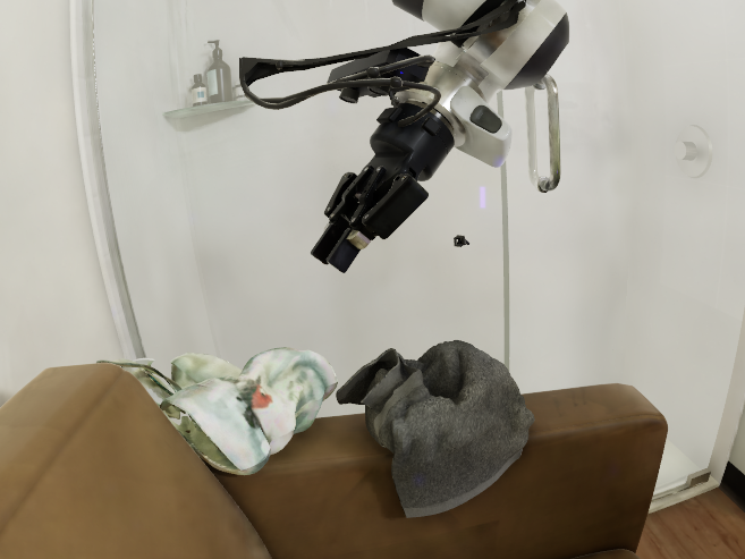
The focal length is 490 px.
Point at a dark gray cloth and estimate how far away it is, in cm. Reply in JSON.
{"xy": [476, 437], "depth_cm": 48.2}
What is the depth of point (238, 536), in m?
0.474
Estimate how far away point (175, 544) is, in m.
0.358
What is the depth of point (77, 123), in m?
0.621
